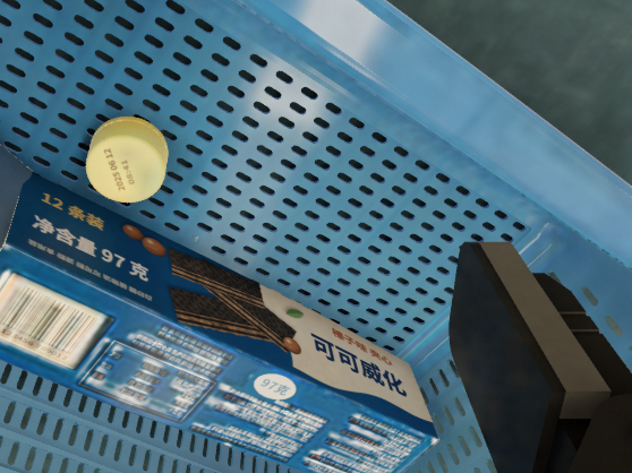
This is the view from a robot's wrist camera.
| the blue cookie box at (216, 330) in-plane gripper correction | 1 cm left and 10 cm down |
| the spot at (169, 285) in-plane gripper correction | 3 cm left and 8 cm down |
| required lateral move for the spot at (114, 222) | left |
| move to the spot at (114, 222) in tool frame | 6 cm left, 7 cm down and 15 cm forward |
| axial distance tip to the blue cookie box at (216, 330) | 12 cm |
